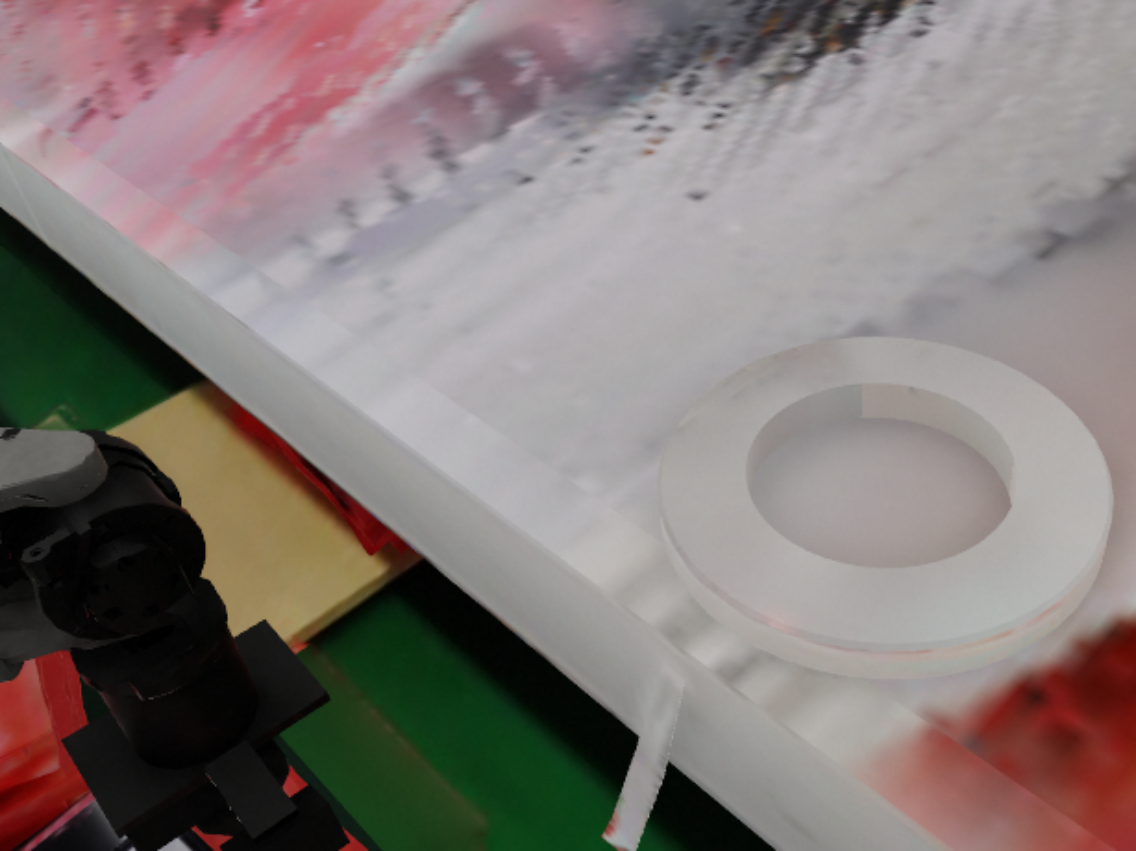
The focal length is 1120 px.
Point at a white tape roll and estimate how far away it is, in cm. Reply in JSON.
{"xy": [905, 382], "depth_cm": 27.2}
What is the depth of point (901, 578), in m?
0.225
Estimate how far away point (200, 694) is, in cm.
48.7
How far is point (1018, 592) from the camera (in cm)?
22.0
